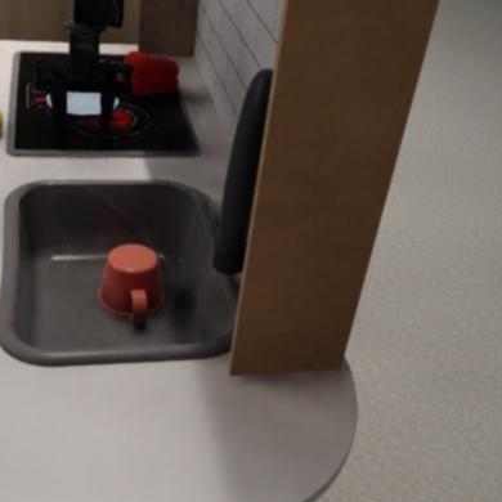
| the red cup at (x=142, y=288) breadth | 5.5 cm |
